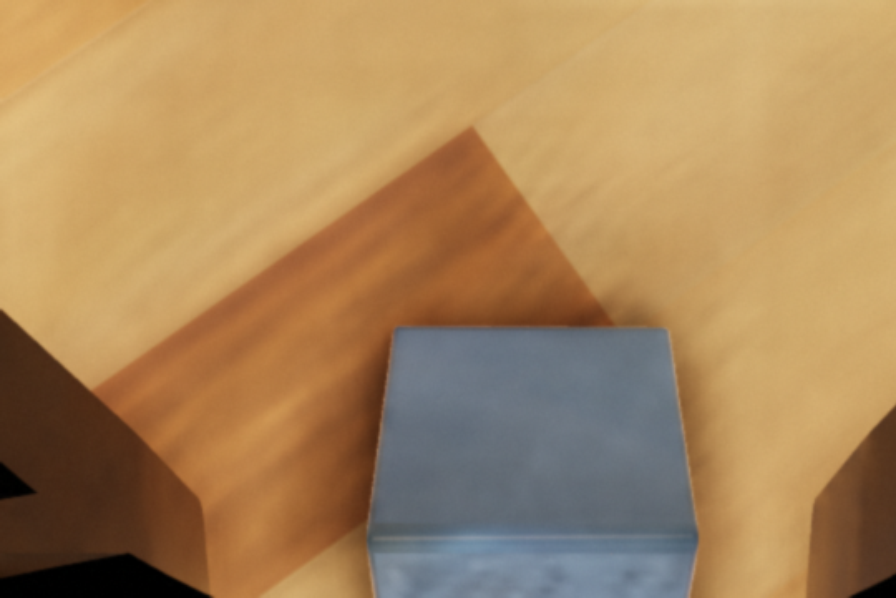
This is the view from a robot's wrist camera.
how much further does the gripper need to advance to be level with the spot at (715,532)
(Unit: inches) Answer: Around 0.5 inches to go.
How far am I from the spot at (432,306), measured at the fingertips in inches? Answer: It measures 1.1 inches.
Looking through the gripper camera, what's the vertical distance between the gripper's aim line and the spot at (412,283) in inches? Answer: Just 0.8 inches up.
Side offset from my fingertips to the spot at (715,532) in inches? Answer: 0.9 inches right to line up with the spot at (715,532).
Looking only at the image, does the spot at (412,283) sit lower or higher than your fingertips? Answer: The spot at (412,283) is higher in the image.
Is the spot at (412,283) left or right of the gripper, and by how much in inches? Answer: About 0.4 inches left.
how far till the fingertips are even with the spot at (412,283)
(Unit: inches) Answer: 0.9 inches or so.
